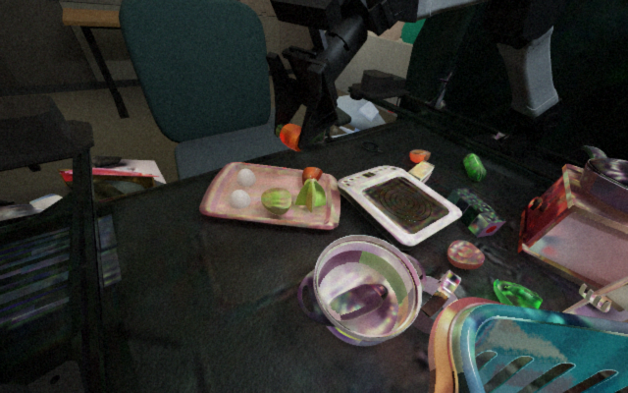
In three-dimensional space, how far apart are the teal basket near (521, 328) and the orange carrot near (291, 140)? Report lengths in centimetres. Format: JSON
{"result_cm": 32.8}
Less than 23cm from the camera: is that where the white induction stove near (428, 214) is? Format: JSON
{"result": false}
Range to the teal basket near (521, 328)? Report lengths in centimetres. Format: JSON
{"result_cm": 16.4}
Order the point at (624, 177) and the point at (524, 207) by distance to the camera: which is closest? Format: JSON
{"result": "point at (624, 177)"}
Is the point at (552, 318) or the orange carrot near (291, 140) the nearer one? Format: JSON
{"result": "point at (552, 318)"}
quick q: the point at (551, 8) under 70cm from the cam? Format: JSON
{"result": true}
